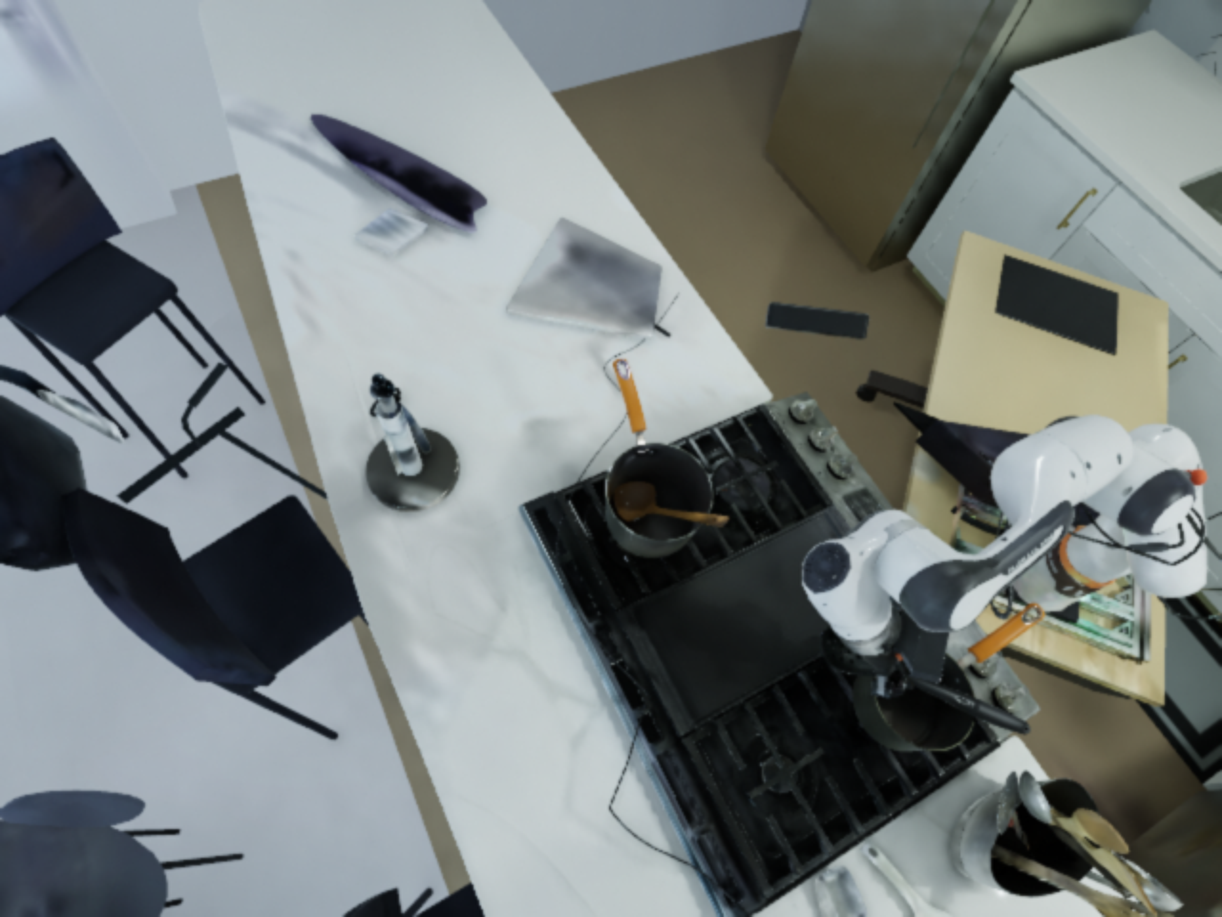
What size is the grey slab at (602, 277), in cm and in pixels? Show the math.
Actual size: about 29.7 cm
Endpoints: (533, 265), (658, 288)
Size in pixels = sqrt((658 - 533)^2 + (288 - 265)^2) = 127 px
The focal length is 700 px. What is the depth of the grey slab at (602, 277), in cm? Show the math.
Depth = focal length * actual size / size in pixels = 700 * 29.7 / 127 = 163.7 cm
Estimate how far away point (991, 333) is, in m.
1.904
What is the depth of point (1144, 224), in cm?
199.8
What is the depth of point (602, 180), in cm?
179.0
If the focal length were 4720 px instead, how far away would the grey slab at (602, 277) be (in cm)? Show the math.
Depth = focal length * actual size / size in pixels = 4720 * 29.7 / 127 = 1103.8 cm
